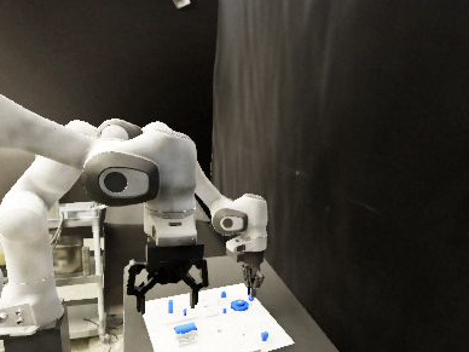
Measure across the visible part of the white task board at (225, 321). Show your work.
Physical size ≈ 38.1 cm
Opposite edges: (152, 343), (265, 309)
Apparent size = sqrt((265 - 152)^2 + (343 - 309)^2) = 118 px
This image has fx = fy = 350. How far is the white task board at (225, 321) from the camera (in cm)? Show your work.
Distance = focal length * physical size / apparent size = 350 * 38.1 / 118 = 113.0 cm
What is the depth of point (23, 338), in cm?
101.5
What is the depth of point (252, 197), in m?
1.11
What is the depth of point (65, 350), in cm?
112.6
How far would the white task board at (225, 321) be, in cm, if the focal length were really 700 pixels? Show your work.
Distance = focal length * physical size / apparent size = 700 * 38.1 / 118 = 226.0 cm
